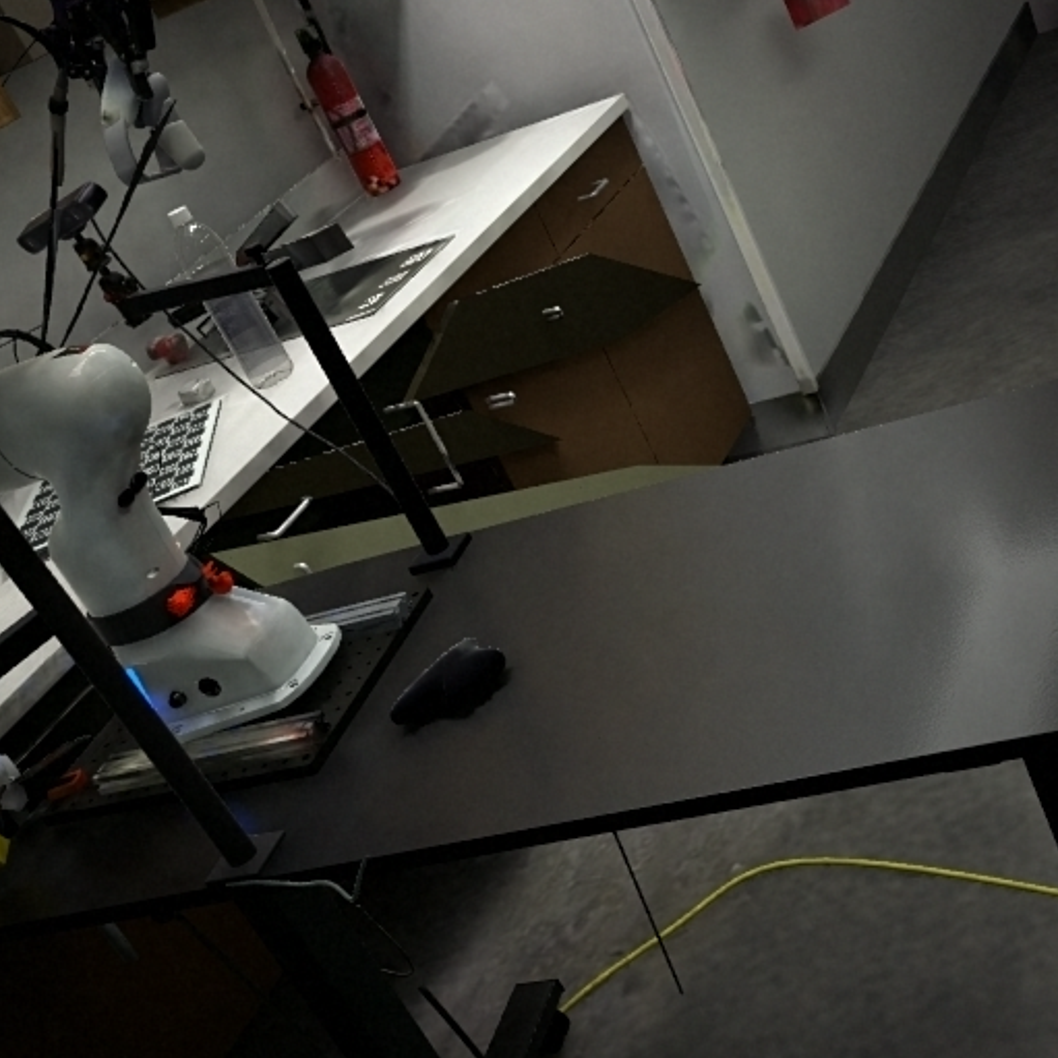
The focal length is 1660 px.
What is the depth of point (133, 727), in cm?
139.9
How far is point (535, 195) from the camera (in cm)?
305.9
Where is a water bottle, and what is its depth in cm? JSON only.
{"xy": [245, 344], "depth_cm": 253.2}
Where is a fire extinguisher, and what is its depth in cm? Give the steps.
Pixel: (326, 79)
Edges: (298, 29), (384, 192)
Apparent size = √((384 − 298)² + (192 − 29)²) = 184 px
True size ≈ 36.1 cm
Distance = focal length × true size ÷ apparent size = 1660 × 36.1 ÷ 184 = 325.7 cm
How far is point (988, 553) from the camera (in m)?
1.43
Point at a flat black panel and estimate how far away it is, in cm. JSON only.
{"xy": [346, 301], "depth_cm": 283.6}
